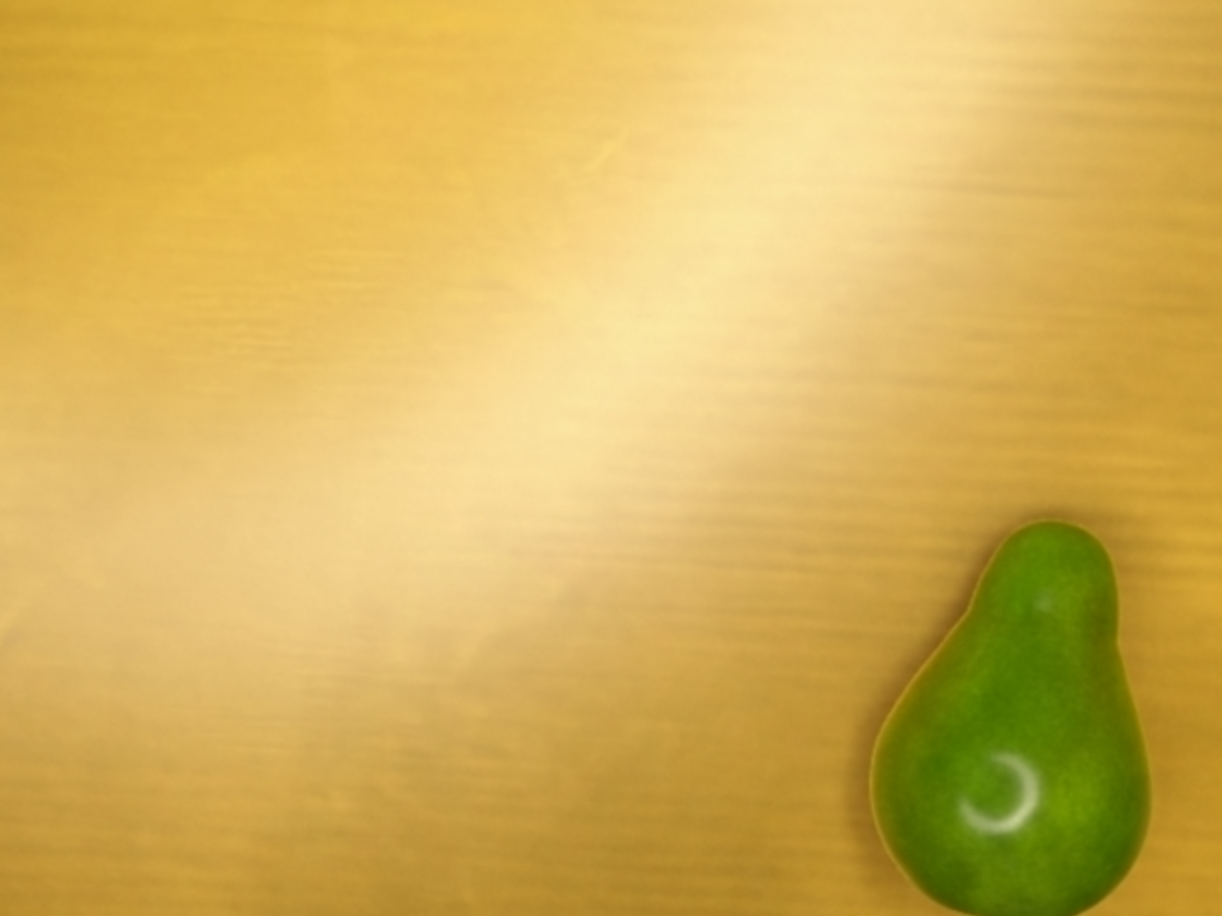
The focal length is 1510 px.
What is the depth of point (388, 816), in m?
0.412
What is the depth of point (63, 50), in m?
0.376
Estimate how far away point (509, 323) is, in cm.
38.5
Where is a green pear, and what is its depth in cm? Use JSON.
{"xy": [1057, 796], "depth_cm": 33.5}
